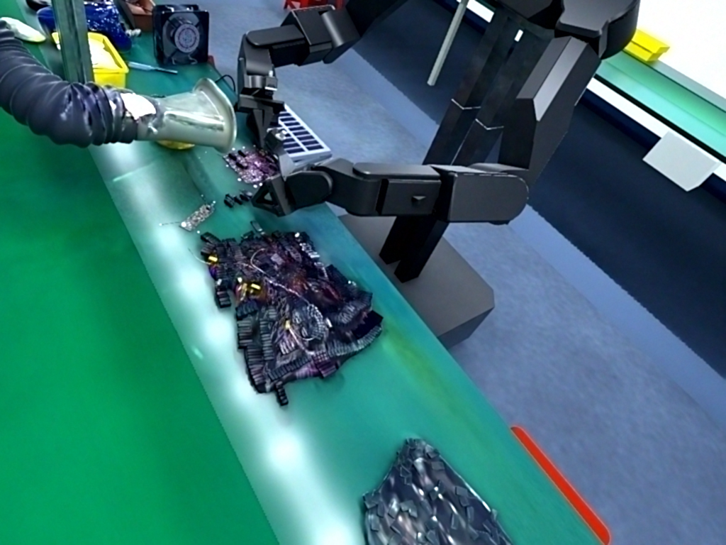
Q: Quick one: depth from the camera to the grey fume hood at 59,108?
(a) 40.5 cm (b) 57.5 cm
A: b
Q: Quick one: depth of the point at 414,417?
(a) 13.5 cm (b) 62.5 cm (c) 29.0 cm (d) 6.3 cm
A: b
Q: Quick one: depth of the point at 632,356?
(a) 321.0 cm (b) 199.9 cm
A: b
